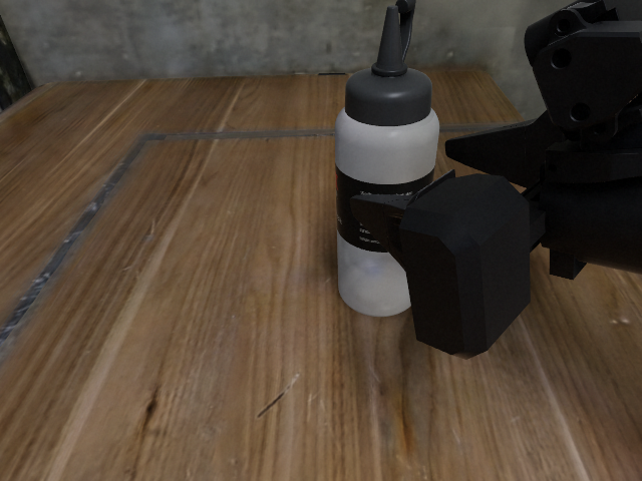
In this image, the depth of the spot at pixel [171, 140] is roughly 57.5 centimeters.
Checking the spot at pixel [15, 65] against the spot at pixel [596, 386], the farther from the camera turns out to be the spot at pixel [15, 65].
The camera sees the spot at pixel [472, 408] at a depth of 27.1 centimeters.
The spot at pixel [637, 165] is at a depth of 15.7 centimeters.
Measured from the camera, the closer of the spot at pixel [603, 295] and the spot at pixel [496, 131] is the spot at pixel [496, 131].
